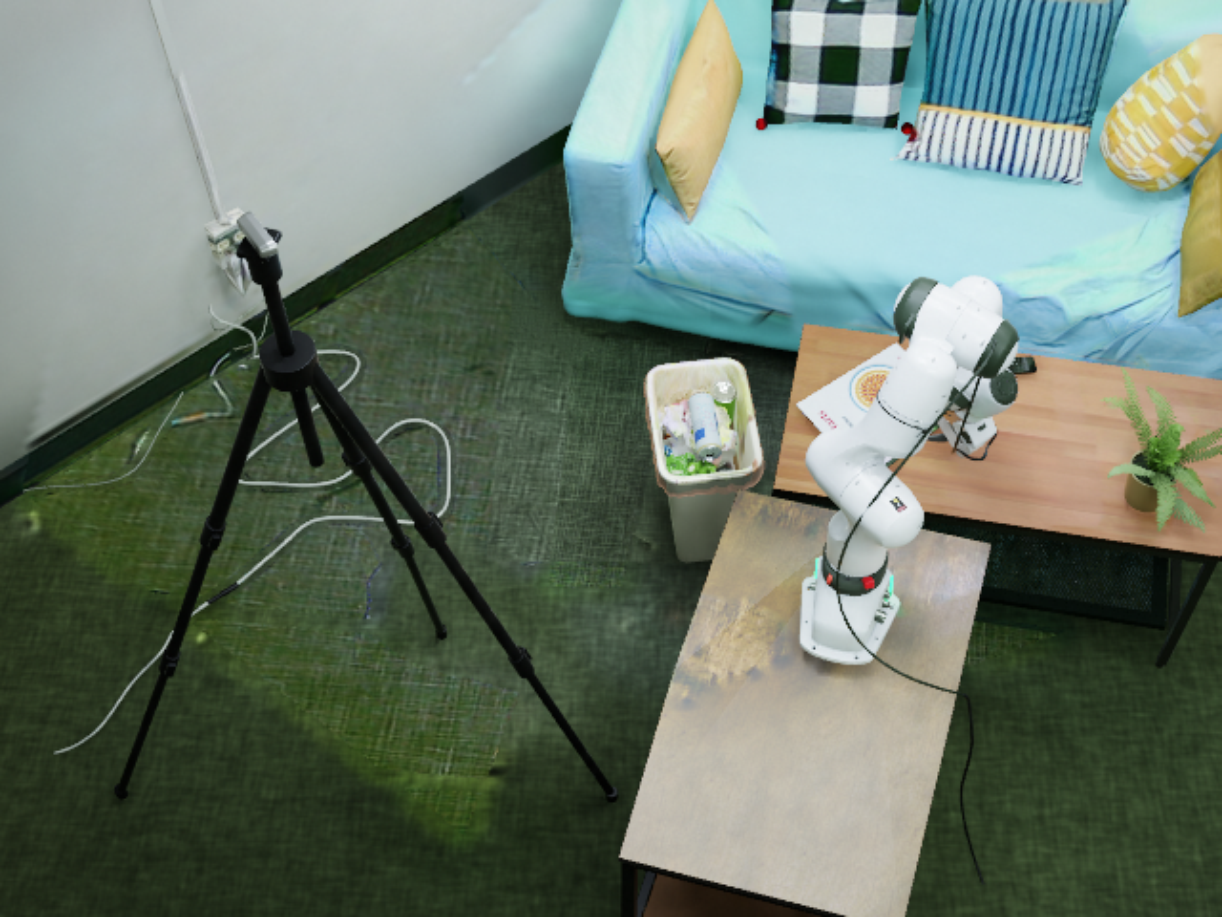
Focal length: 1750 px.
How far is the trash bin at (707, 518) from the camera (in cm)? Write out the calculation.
Actual size: about 23.7 cm
Edges: (655, 467), (761, 448)
Size in pixels = sqrt((761 - 655)^2 + (467 - 448)^2) = 108 px
Depth = focal length * actual size / size in pixels = 1750 * 23.7 / 108 = 384.0 cm
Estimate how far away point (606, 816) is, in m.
3.73
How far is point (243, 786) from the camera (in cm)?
381.6
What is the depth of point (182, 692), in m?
3.96
